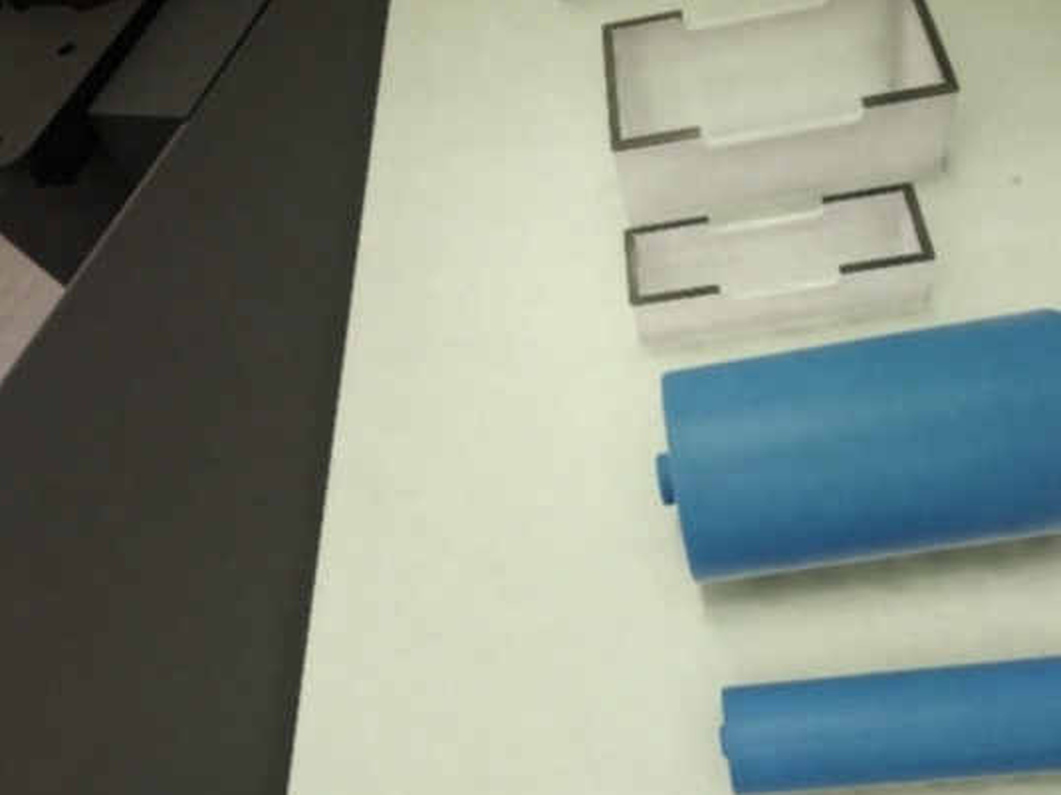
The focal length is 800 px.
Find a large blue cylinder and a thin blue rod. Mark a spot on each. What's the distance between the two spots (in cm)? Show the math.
Large blue cylinder: at (952, 468), depth ≈ 10.5 cm
Thin blue rod: at (1054, 706), depth ≈ 10.3 cm
Offset in the image plane ≈ 3.3 cm
Depth offset = 10.5 - 10.3 = 0.2 cm
Straight-line distance = √(offset in the image plane² + depth offset²) = √(3.3² + 0.2²) = 3.3 cm
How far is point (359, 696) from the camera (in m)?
0.133
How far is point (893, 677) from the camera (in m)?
0.110
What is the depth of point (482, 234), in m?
0.179
